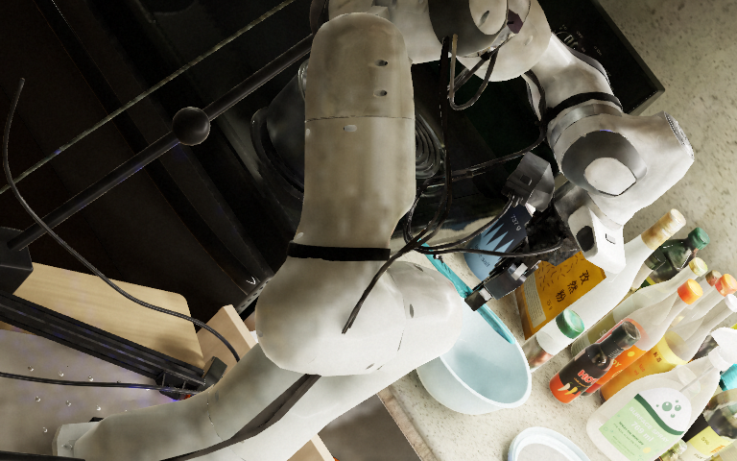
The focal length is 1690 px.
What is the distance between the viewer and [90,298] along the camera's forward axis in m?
2.017

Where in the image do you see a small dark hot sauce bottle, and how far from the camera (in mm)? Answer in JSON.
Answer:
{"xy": [593, 367], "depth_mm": 2399}

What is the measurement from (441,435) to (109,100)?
2.034ft

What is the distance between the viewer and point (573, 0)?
8.382 ft

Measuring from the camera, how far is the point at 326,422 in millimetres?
1721

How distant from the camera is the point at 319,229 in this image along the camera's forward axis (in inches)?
64.04

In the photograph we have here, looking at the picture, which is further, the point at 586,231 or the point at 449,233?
the point at 449,233

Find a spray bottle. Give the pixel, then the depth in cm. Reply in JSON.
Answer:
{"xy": [650, 416], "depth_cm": 237.9}

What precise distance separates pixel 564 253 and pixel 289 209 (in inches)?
14.41

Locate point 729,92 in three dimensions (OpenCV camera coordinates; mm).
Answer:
(543, -207, 2539)

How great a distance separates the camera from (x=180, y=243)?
2.255 metres

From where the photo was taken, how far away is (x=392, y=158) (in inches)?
64.60

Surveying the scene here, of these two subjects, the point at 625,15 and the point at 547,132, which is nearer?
the point at 547,132

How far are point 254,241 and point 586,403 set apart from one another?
0.609 m

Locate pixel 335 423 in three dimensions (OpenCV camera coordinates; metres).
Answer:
(-0.045, 0.262, 2.299)

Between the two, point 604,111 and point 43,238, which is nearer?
point 604,111

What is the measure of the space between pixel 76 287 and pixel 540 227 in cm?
58.2

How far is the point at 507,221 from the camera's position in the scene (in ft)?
8.113

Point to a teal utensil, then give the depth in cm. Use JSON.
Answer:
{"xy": [502, 330], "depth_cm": 220.8}

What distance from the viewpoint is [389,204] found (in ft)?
5.365
